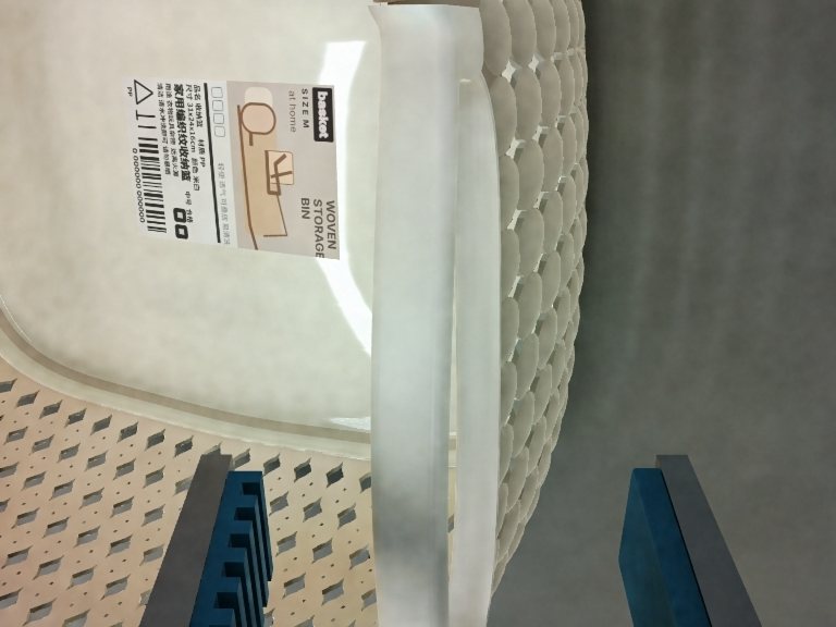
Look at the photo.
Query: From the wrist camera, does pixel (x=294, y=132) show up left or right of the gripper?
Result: Left
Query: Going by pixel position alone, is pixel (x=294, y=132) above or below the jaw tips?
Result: Above
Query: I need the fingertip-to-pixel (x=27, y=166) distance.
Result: 27.7 cm
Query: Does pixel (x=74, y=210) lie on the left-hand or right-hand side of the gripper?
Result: Left
